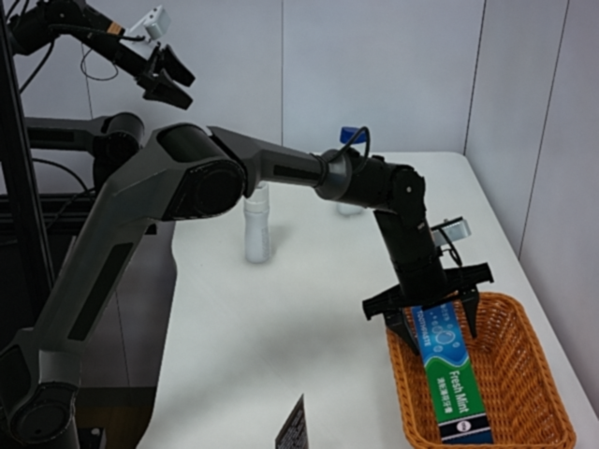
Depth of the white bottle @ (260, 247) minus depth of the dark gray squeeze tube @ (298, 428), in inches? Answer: About 18 inches.
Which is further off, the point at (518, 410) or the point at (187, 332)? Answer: The point at (187, 332).
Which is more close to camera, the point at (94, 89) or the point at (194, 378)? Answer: The point at (194, 378).
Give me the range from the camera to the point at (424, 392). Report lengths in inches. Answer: About 40 inches.
